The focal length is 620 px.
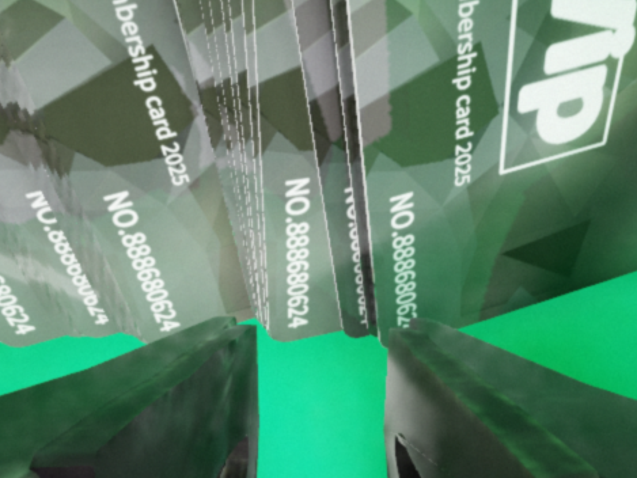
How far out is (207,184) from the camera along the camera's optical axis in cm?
8.5

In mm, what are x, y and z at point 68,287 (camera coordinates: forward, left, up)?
(97, 39, -7)

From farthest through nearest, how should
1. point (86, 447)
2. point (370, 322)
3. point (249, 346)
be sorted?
point (370, 322) → point (249, 346) → point (86, 447)

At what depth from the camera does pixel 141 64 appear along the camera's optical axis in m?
0.073

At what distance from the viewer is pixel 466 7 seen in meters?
0.066

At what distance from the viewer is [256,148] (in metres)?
0.077

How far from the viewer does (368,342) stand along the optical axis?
0.345ft

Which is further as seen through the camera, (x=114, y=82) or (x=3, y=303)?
(x=3, y=303)

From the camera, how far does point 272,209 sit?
0.269ft

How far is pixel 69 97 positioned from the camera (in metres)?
0.073

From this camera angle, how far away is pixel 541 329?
0.103 meters

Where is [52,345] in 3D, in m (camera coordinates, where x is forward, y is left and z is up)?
(0.113, 0.048, -0.019)

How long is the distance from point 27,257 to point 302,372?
0.151 feet

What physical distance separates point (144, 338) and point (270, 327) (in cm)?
2.1

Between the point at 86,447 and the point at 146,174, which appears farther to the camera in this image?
the point at 146,174

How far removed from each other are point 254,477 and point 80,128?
0.046 meters

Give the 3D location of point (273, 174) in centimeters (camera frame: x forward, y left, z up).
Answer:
(7.9, 0.6, 0.8)

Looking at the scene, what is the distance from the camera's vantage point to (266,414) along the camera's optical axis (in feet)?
0.320

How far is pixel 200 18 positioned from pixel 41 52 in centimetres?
1.8

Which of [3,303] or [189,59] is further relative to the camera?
[3,303]

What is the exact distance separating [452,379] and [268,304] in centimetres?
5.3

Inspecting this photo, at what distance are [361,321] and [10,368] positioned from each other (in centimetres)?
6.3

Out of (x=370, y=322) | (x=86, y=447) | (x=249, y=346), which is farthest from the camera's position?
(x=370, y=322)
